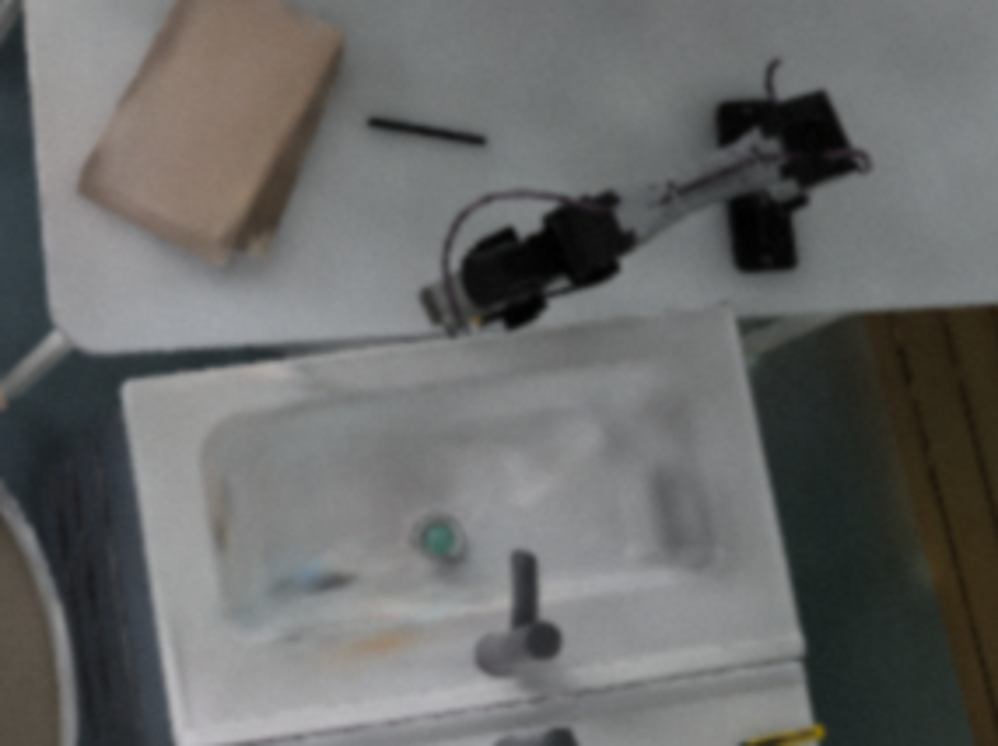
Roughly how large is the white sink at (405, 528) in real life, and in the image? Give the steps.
Physical size ≈ 71.3 cm
Edges: (147, 568), (767, 472)
Size in pixels = √((767 − 147)² + (568 − 472)²) = 627 px
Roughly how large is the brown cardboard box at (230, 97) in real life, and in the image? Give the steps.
Physical size ≈ 29.9 cm
Edges: (161, 237), (280, 0)
Size in pixels = √((280 − 161)² + (237 − 0)²) = 265 px
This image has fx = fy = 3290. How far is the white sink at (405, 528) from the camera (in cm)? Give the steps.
Distance from the camera = focal length × physical size ÷ size in pixels = 3290 × 71.3 ÷ 627 = 374.1 cm
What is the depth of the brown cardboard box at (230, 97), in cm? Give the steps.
Distance from the camera = focal length × physical size ÷ size in pixels = 3290 × 29.9 ÷ 265 = 371.2 cm
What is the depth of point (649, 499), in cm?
371.1
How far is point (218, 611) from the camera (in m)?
3.535
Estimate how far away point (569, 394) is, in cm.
373.3
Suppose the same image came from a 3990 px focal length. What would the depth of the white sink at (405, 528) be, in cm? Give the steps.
Distance from the camera = focal length × physical size ÷ size in pixels = 3990 × 71.3 ÷ 627 = 453.7 cm
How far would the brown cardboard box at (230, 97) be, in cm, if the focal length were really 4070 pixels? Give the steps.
Distance from the camera = focal length × physical size ÷ size in pixels = 4070 × 29.9 ÷ 265 = 459.2 cm
